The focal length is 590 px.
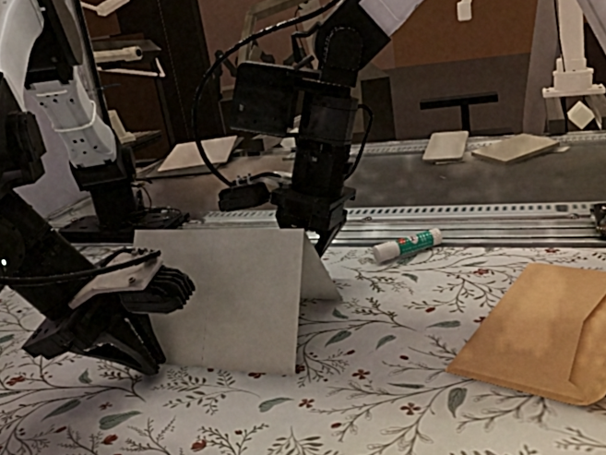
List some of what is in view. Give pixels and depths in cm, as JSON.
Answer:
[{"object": "beige rectangular slab", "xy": [515, 151], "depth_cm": 102.2}, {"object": "cream rectangular slab", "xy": [440, 149], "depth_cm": 110.5}, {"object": "brown envelope", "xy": [564, 320], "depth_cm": 51.6}]

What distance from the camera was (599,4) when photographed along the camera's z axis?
563 mm

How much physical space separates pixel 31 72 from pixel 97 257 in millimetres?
290

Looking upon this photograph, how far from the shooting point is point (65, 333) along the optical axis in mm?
467

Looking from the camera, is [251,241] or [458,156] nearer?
[251,241]

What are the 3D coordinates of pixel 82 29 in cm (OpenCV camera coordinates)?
(-42.5, -38.2, 114.9)

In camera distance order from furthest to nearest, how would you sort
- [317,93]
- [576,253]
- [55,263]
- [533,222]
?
[533,222], [576,253], [317,93], [55,263]

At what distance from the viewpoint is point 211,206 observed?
1.024 metres

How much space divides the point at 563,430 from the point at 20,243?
16.22 inches

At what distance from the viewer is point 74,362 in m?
0.601

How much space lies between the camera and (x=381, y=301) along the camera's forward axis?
24.25 inches

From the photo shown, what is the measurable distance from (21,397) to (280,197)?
0.994ft

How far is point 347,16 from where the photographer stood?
1.802 ft

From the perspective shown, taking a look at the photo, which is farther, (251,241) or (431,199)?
(431,199)

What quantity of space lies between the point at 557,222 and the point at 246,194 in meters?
0.393

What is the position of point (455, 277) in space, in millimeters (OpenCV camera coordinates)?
(167, 54, 640)

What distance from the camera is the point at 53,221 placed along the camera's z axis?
1.072 metres

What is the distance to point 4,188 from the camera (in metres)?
0.446
